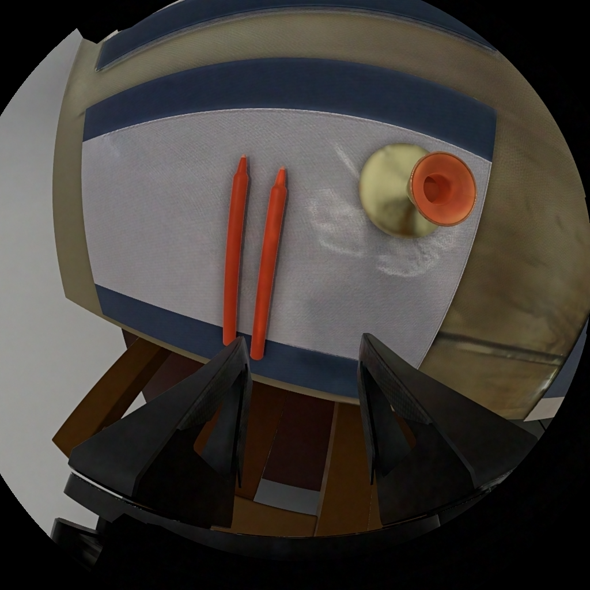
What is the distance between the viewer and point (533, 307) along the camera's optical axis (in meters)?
0.154

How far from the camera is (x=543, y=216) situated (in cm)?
12.2

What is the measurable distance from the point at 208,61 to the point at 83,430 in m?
0.508

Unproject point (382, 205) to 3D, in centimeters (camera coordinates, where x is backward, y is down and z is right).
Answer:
(-14.5, -6.0, 5.9)

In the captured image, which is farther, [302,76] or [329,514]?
[329,514]

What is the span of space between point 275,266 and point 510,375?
0.297m

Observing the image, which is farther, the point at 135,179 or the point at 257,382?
the point at 257,382

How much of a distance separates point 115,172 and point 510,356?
47.8cm

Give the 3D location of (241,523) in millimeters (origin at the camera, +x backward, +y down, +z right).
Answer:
(-197, 290, -68)

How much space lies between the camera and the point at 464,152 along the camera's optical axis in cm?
12.2

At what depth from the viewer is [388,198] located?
0.459ft

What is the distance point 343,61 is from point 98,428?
1.770 feet

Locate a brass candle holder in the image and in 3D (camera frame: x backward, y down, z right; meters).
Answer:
(403,186), at (-0.130, -0.069, 0.069)

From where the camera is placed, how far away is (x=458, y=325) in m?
0.182

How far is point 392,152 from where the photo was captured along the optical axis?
0.130m

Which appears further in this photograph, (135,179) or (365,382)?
(135,179)

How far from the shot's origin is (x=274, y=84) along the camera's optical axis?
130 millimetres

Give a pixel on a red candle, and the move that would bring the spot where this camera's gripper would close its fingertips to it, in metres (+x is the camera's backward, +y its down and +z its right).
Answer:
(281, 193), offset (-0.055, -0.094, -0.013)

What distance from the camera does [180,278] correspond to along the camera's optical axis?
215 mm
